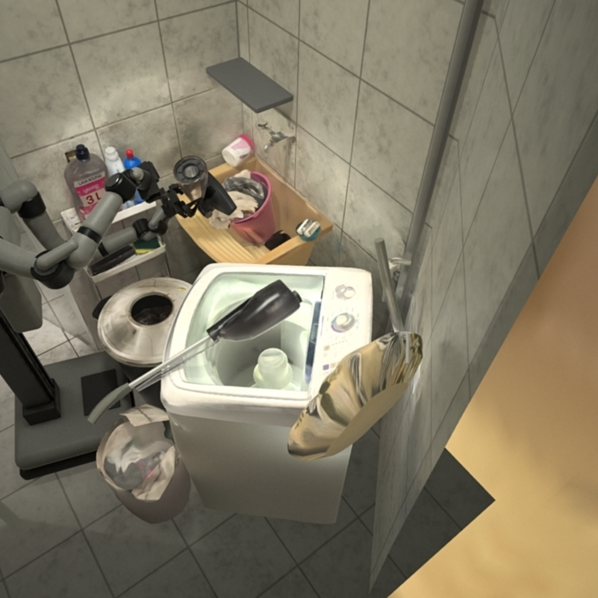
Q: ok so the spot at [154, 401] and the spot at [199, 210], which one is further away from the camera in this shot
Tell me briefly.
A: The spot at [154, 401] is farther.
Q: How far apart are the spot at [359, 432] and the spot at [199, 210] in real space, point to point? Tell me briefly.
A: roughly 1.08 m
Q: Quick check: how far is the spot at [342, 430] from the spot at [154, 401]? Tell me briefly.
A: Somewhere around 1.37 m.
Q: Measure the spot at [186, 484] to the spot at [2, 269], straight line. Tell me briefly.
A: Just about 1.11 m.
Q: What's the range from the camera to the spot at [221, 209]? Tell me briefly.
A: About 2.01 m from the camera.
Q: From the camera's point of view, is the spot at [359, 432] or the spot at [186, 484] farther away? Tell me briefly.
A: It would be the spot at [186, 484].
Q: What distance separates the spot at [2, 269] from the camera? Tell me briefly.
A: Somewhere near 1.40 m.
